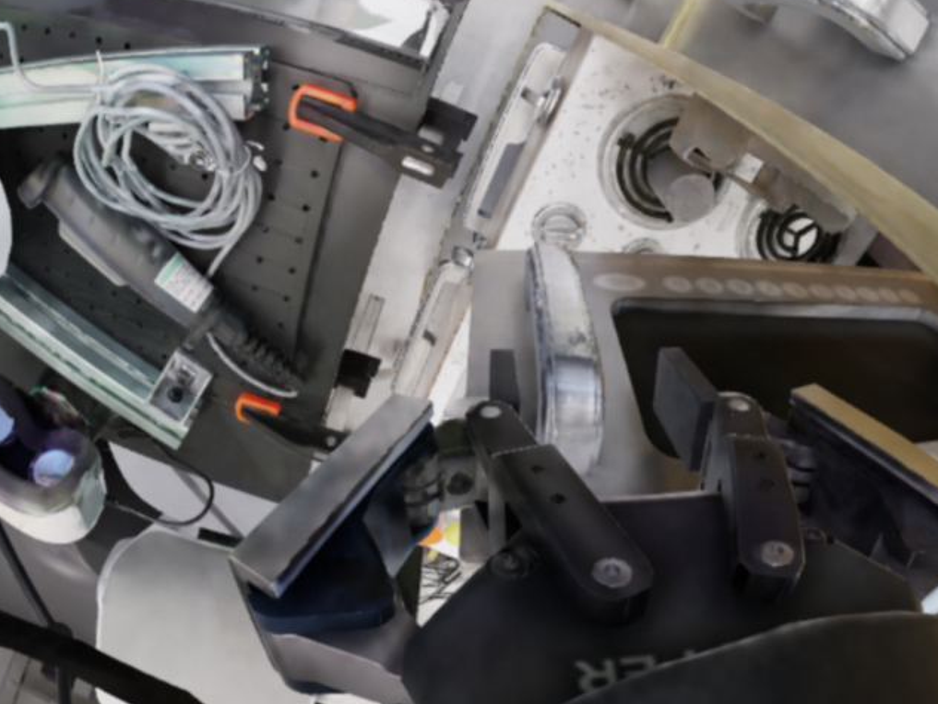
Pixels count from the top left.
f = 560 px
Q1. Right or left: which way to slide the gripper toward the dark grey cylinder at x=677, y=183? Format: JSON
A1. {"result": "right"}

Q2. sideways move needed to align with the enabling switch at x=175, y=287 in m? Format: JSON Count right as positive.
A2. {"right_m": -0.247}

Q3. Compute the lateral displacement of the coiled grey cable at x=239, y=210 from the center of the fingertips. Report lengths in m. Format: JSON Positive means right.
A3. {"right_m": -0.185}

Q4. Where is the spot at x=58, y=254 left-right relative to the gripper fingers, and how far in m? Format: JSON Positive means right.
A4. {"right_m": -0.385}

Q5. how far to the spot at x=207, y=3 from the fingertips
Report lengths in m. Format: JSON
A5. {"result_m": 0.310}

